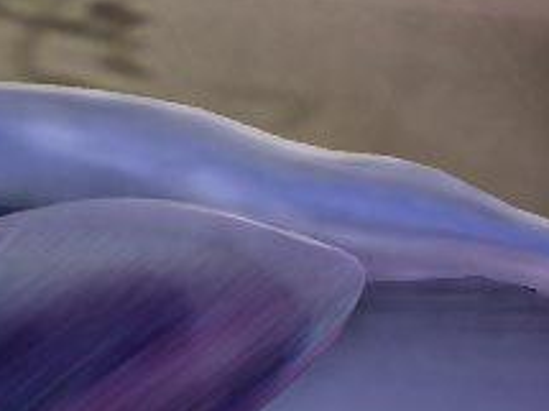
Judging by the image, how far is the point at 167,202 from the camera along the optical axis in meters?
1.214

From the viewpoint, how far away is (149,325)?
1232 millimetres

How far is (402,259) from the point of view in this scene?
1226 millimetres

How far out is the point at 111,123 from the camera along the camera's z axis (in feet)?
4.095

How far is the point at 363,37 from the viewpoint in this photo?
138.1 cm

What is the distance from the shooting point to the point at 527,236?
123.9 centimetres

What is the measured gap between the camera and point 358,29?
1382 millimetres

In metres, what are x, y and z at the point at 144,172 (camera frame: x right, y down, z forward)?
(-0.028, -0.007, 1.239)

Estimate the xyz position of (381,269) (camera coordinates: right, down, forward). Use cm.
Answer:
(2.3, 1.4, 122.5)

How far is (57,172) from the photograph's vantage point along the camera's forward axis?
124.0 cm

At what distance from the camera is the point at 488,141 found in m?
1.366
